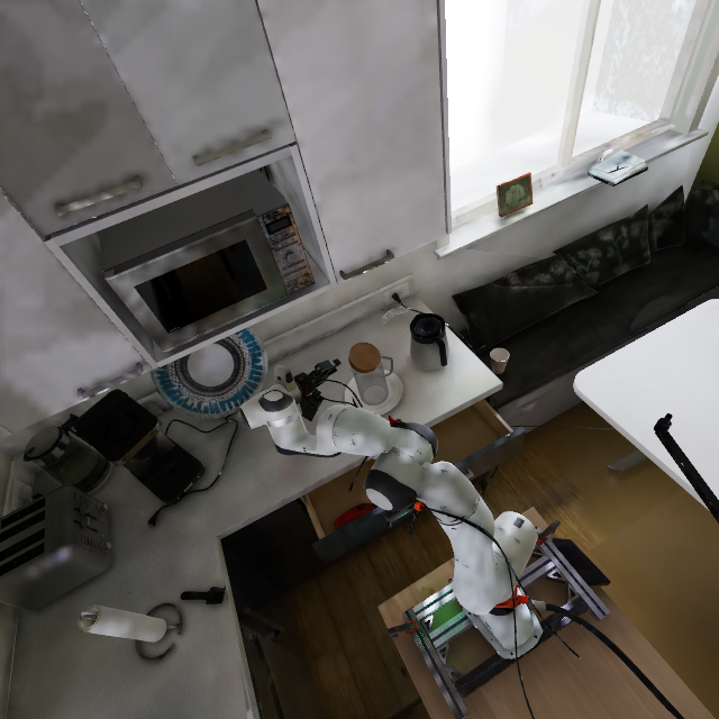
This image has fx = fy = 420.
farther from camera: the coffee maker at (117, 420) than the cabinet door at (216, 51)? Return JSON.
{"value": true}
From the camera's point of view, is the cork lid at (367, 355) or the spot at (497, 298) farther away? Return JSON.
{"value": "spot at (497, 298)"}
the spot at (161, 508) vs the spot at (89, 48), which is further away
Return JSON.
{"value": "spot at (161, 508)"}
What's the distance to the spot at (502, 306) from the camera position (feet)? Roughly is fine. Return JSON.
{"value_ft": 7}
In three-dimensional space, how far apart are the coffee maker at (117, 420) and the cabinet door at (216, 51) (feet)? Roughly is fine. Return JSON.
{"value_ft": 3}
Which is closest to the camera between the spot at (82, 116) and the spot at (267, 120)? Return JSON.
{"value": "spot at (82, 116)"}
